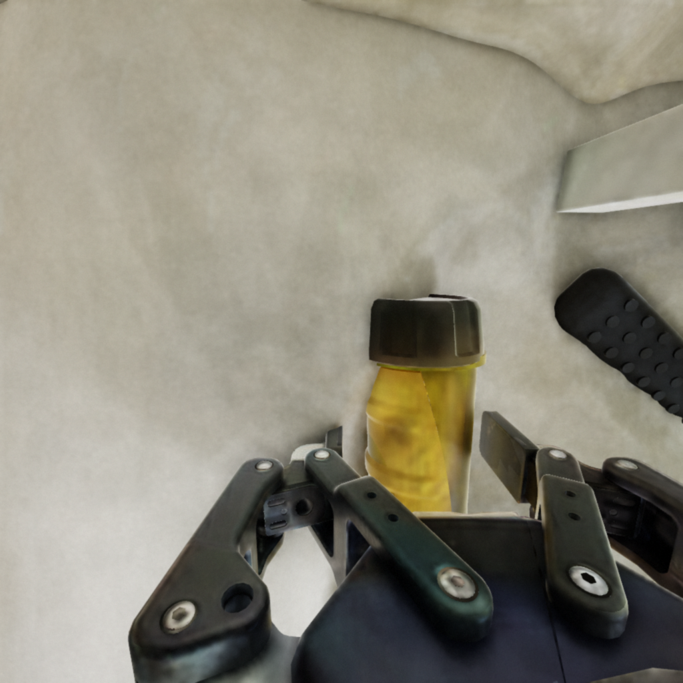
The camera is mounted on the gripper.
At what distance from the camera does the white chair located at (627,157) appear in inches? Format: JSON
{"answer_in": 5.6}

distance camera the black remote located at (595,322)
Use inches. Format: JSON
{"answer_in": 7.5}

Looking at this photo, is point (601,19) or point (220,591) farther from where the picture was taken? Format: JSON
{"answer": "point (601,19)"}

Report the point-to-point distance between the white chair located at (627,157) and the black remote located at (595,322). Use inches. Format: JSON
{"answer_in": 3.4}

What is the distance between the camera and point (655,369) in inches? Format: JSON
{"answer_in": 7.9}

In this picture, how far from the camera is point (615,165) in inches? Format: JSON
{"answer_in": 5.8}

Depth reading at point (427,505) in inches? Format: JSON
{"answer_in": 5.4}

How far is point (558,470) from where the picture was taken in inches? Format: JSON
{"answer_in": 4.1}

